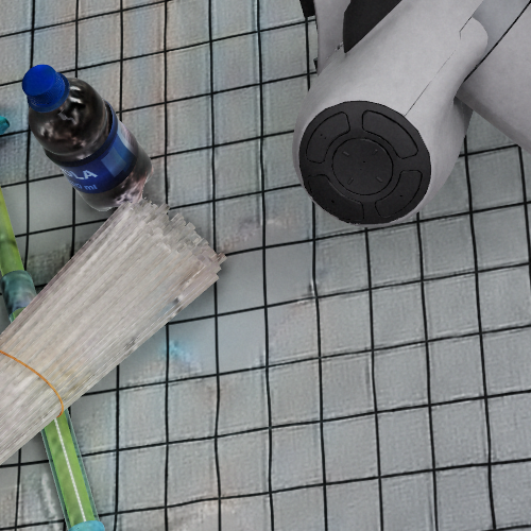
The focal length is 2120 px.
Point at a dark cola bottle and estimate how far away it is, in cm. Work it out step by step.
Location: (84, 125)
Edges: (59, 167), (119, 120)
Apparent span = sqrt((119 - 59)**2 + (167 - 120)**2) = 76 px
True span ~ 5.5 cm
Distance = focal length * true span / apparent span = 2120 * 5.5 / 76 = 153.4 cm
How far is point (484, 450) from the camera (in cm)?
138.2
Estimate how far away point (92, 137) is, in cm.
147.8
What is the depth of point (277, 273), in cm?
150.2
